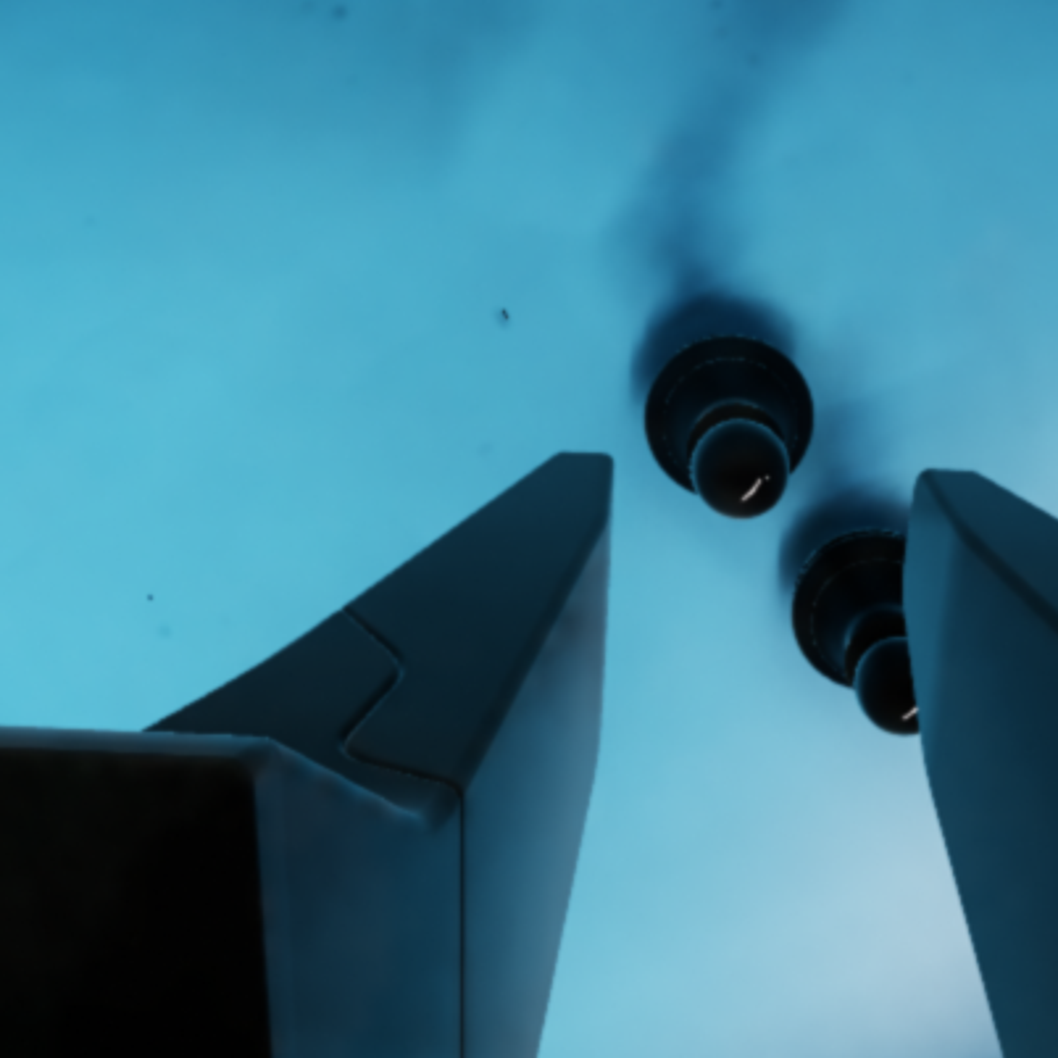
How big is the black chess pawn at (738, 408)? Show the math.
Actual span ≈ 1.6 cm
Edges: (681, 487), (781, 350)
Span in the image = √((781 − 681)² + (487 − 350)²) = 170 px
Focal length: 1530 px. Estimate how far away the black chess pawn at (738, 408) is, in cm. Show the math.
Depth = focal length × actual span ÷ span in the image = 1530 × 1.6 ÷ 170 = 14.4 cm
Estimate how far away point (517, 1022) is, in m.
0.078
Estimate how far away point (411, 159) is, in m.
0.142
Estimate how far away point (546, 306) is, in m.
0.145
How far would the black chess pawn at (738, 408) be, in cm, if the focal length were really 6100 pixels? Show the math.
Depth = focal length × actual span ÷ span in the image = 6100 × 1.6 ÷ 170 = 57.4 cm
